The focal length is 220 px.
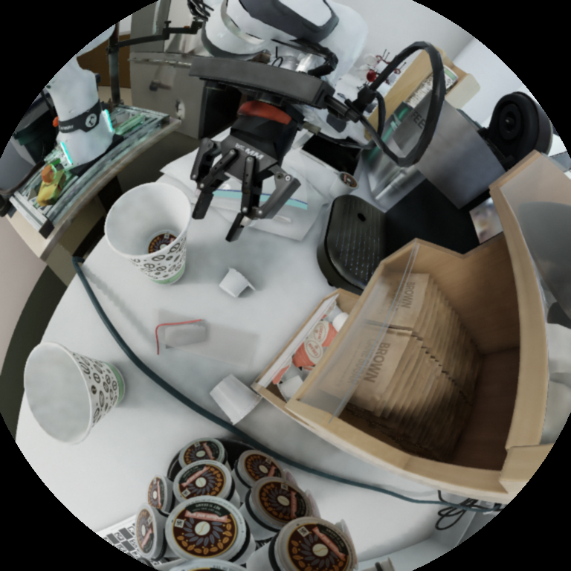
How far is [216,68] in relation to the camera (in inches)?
4.19

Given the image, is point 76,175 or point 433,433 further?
point 76,175

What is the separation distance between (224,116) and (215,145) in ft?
6.306

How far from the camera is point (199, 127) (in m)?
1.301

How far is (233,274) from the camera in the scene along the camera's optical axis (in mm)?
263

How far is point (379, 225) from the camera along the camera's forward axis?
382 millimetres

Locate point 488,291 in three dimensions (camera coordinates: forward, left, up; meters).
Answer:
(0.132, -0.183, -0.005)

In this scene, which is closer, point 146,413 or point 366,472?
point 146,413

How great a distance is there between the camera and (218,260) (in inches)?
11.56

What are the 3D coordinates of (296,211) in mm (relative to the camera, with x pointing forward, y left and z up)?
(368, -19, 132)

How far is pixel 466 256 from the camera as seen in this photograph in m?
0.135

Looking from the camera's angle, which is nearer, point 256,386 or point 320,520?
point 320,520

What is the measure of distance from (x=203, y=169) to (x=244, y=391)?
0.280 m

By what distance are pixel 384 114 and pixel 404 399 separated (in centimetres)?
20.7

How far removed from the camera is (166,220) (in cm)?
22.4

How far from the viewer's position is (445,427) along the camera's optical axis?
0.121 meters

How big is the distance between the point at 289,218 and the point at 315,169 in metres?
0.181
